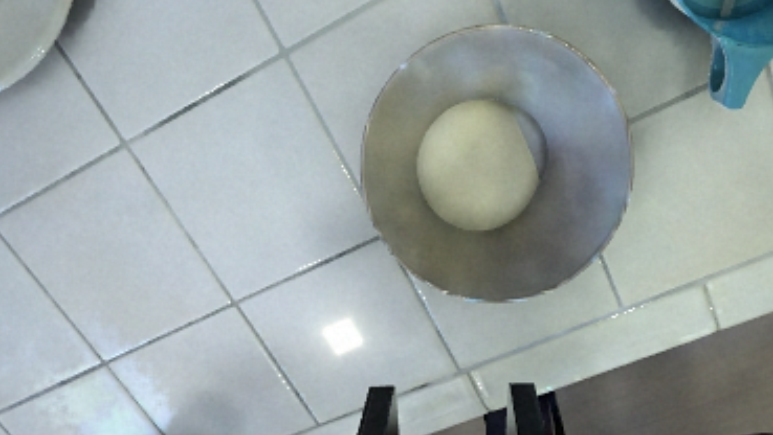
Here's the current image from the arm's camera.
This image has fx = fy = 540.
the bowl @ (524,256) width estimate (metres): 0.13
